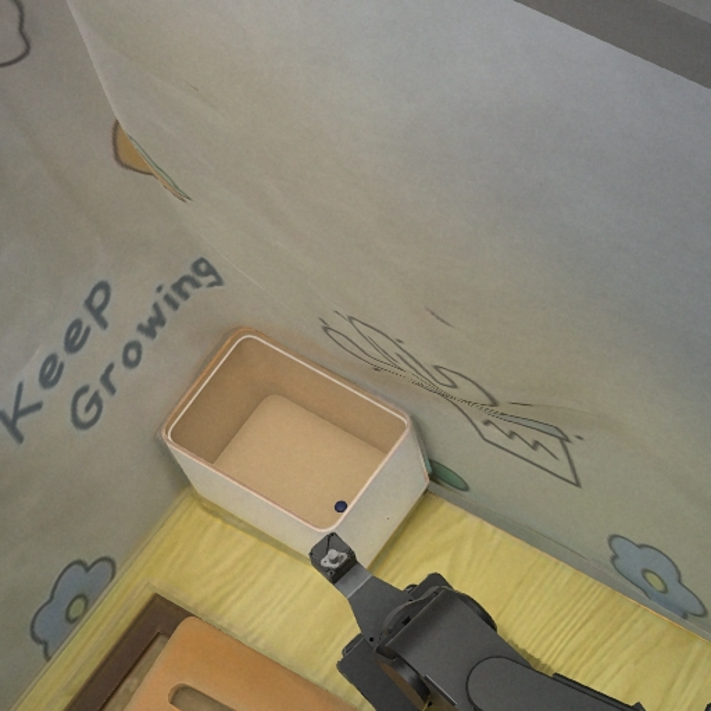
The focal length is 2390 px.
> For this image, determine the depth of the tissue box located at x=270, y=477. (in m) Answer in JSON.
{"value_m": 1.96}
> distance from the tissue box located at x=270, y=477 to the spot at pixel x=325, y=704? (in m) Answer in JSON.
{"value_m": 0.23}
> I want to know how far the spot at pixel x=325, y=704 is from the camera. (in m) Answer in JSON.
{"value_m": 1.81}
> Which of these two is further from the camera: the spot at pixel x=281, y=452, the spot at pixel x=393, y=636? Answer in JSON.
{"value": "spot at pixel x=281, y=452"}
